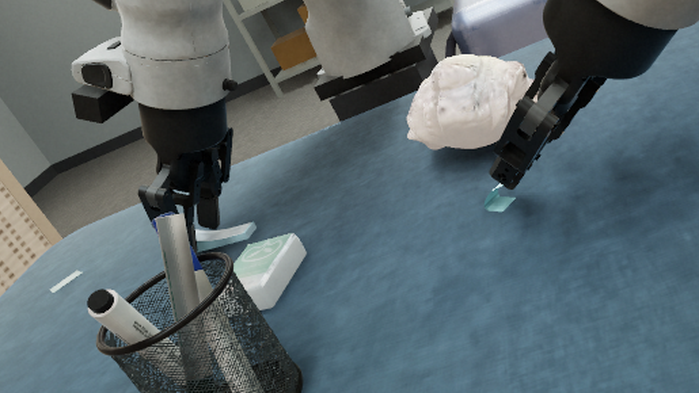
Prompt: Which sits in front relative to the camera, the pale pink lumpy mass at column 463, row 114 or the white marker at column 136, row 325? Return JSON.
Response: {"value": "white marker"}

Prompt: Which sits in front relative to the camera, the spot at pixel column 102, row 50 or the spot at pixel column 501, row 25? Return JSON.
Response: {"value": "spot at pixel column 102, row 50"}

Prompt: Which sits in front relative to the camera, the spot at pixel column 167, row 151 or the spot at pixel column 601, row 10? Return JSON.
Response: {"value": "spot at pixel column 601, row 10"}

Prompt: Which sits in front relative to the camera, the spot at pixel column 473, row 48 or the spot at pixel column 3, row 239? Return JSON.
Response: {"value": "spot at pixel column 473, row 48"}

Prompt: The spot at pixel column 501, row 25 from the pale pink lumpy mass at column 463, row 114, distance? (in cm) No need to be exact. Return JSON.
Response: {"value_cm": 46}

